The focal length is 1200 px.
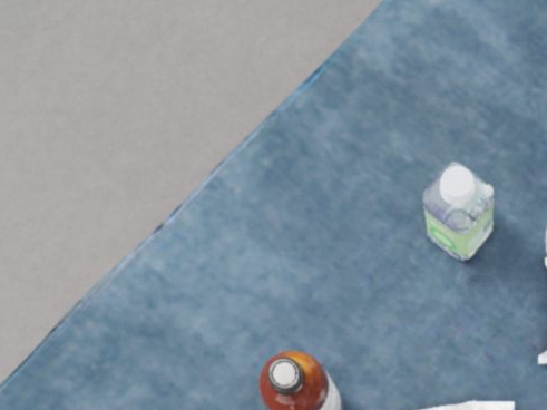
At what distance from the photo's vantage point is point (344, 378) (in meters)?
1.28

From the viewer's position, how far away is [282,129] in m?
1.39

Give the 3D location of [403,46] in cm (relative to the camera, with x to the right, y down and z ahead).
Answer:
(15.2, -18.5, 139.9)

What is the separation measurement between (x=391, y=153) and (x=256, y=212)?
0.17 metres

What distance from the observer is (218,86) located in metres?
2.25

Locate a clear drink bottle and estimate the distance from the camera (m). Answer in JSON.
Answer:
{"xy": [449, 231], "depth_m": 1.221}

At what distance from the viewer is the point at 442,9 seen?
4.613ft

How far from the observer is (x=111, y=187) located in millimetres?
2217

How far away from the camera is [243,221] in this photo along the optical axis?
1.36 meters

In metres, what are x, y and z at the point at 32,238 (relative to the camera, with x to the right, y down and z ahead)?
(-0.444, 0.063, 2.209)

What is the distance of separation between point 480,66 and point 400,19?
4.38 inches

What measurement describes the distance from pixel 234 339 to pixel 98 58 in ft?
3.68

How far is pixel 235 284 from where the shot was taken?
52.65 inches

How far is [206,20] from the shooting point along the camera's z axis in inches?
90.52
